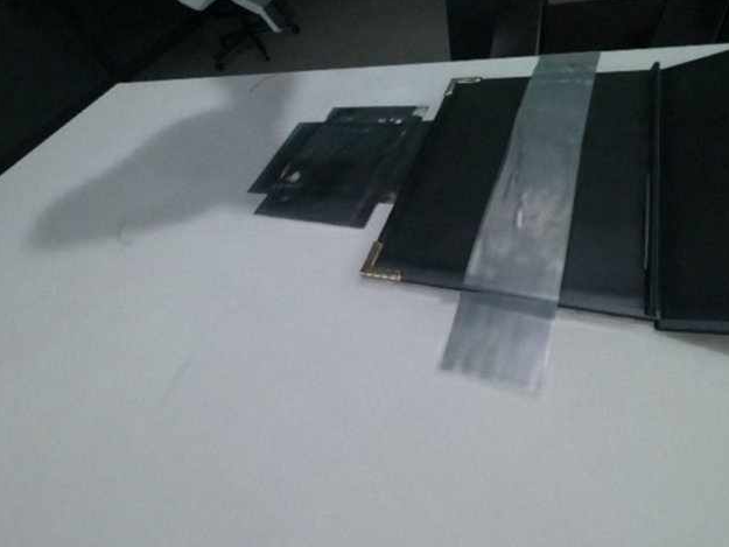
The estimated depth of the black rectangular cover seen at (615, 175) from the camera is 235 mm.
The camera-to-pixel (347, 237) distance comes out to 272 mm.
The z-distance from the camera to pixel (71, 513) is 208 mm.
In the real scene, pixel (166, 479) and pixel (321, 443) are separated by 86 mm, point to point.
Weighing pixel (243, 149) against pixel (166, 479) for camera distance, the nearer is pixel (166, 479).
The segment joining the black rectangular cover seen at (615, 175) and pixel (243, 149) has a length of 326 mm.
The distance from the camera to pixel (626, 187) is 228 mm.
